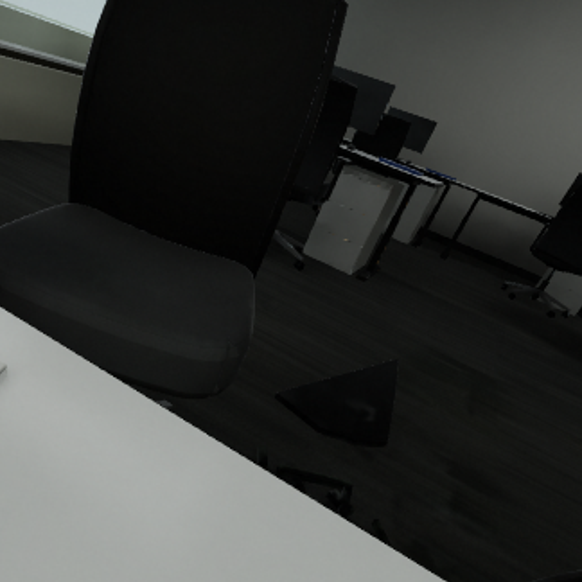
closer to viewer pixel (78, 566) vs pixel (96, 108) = pixel (78, 566)
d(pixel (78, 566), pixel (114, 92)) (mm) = 1154
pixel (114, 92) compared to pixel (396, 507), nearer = pixel (114, 92)
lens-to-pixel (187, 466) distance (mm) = 207
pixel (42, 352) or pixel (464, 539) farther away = pixel (464, 539)
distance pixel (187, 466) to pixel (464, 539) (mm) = 1607
